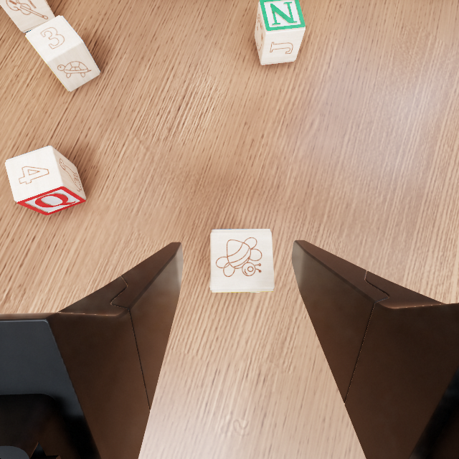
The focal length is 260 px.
lateral offset of the white cube at pixel (272, 47) from the gripper fingers?
Answer:
35 mm to the right.
lateral offset of the surface at (22, 229) from the gripper fingers?
Answer:
145 mm to the left.
lateral offset of the surface at (36, 70) from the gripper fingers?
Answer:
152 mm to the left.
lateral offset of the surface at (95, 252) from the gripper fingers?
Answer:
93 mm to the left.
which way in the cam pic up or down so the jaws face the white cube at pixel (272, 47)
Answer:
Up from the camera's view.
